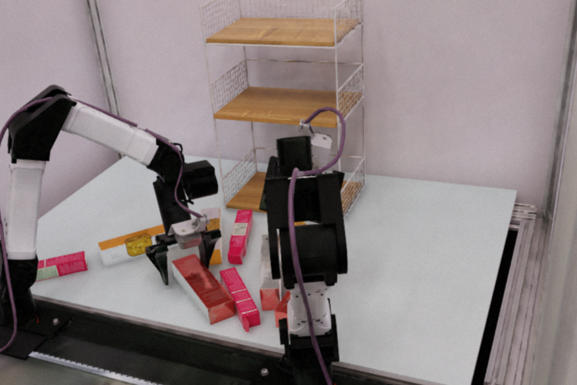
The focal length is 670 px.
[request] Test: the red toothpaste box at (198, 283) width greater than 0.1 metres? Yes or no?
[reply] no
